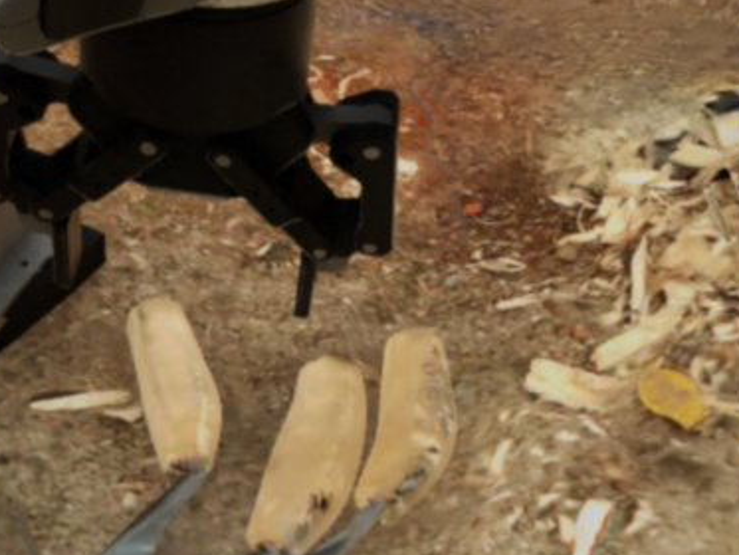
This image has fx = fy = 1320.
Tell me how far it is between the sickle at (x=389, y=480) and the point at (x=183, y=375).
Roughly 0.132 meters
how far away is the sickle at (x=389, y=480) from the camera in this shot
Roughly 0.712 meters
How far away does the point at (x=308, y=468) sit from the point where this was shot?
Roughly 0.694 meters
Now determine: the point at (x=64, y=76) or the point at (x=183, y=375), which is farther from the camera?
The point at (x=183, y=375)
Give the depth of the point at (x=391, y=215) relative to the camera.
Roughly 0.476 meters
Between the point at (x=64, y=76) and the point at (x=308, y=468), what's the distance?
Roughly 0.302 meters
For this image, determine the depth of the point at (x=387, y=472).
Roughly 0.716 meters
